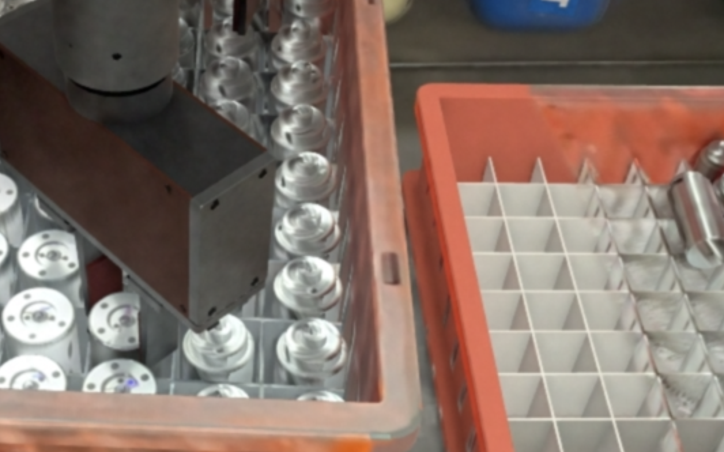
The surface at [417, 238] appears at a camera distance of 44.3 inches.
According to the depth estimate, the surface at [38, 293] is 24.7 inches from the camera.
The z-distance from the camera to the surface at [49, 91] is 20.0 inches.
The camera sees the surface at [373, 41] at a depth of 29.4 inches.
